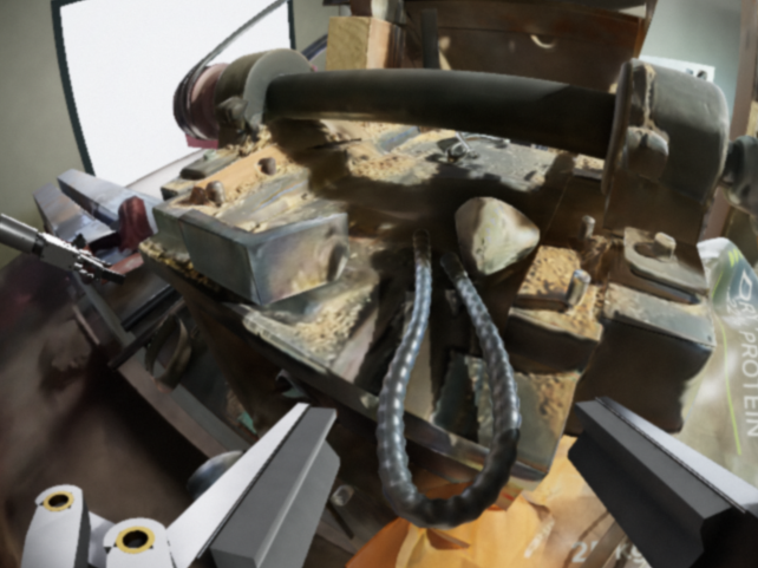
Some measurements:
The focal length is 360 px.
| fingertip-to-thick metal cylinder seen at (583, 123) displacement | 8.7 cm to the right, 13.6 cm up and 8.3 cm forward |
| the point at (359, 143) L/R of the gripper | Left |
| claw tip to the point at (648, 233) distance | 14.6 cm |
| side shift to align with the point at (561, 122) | 7.5 cm to the right |
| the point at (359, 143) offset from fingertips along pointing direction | 23.3 cm |
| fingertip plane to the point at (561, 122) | 8.9 cm |
